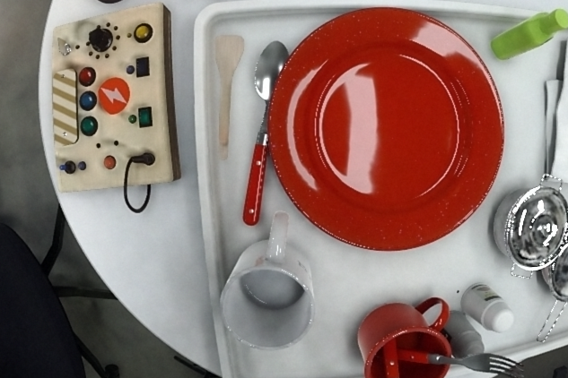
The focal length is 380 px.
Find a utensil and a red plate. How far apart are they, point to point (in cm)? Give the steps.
Utensil: pixel (277, 52), depth ~ 37.2 cm
Red plate: pixel (350, 150), depth ~ 39.6 cm
Gap in the image plane ~ 12.4 cm
Depth gap = 39.6 - 37.2 = 2.4 cm
Total distance = sqrt(gap in the image plane**2 + depth gap**2) = sqrt(12.4**2 + 2.4**2) = 12.6 cm
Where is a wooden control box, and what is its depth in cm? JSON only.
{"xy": [126, 84], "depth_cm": 35.8}
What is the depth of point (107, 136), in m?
0.358
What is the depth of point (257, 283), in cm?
39.1
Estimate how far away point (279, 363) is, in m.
0.403
